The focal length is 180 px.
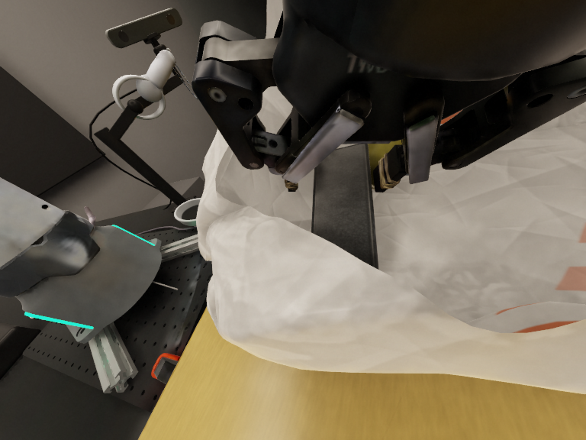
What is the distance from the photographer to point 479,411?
3.57 inches

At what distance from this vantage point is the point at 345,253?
6.3cm

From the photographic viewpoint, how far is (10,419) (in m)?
0.302

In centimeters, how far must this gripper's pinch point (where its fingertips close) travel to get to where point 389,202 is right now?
7.2

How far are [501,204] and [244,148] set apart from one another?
209 millimetres

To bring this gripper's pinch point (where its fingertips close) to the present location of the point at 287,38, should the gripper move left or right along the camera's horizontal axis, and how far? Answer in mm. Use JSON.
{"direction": "left", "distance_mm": 40}

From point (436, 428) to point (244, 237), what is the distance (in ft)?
0.462

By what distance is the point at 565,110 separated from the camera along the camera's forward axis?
0.221 ft

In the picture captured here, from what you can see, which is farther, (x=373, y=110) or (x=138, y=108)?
(x=138, y=108)

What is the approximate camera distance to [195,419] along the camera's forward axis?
0.133 metres

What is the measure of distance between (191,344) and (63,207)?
62.76 inches

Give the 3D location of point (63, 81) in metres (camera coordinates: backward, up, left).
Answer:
(-1.096, 0.855, 1.415)

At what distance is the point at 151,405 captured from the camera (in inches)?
8.76

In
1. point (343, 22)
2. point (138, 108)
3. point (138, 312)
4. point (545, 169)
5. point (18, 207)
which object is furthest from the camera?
point (138, 108)

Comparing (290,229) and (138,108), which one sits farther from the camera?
(138,108)

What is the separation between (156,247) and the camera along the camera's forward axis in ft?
1.191

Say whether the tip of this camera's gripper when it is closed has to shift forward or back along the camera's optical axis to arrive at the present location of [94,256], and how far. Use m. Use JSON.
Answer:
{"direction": "forward", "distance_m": 0.089}

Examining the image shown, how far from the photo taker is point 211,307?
0.095 meters

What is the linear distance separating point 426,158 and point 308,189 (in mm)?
115

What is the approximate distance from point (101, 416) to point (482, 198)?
535 mm

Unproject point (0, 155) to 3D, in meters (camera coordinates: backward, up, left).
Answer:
(-0.875, 0.318, 1.442)

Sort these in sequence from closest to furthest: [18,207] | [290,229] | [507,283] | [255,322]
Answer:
[255,322], [290,229], [507,283], [18,207]

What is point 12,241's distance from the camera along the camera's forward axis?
0.198m

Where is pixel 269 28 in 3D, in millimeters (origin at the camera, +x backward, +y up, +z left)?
(-129, 138, 17)

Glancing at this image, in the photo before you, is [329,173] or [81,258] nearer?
[329,173]

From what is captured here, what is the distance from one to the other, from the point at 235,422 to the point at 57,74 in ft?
6.457

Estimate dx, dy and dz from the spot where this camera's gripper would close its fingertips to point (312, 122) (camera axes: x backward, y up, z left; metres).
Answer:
(0.088, 0.010, 0.030)
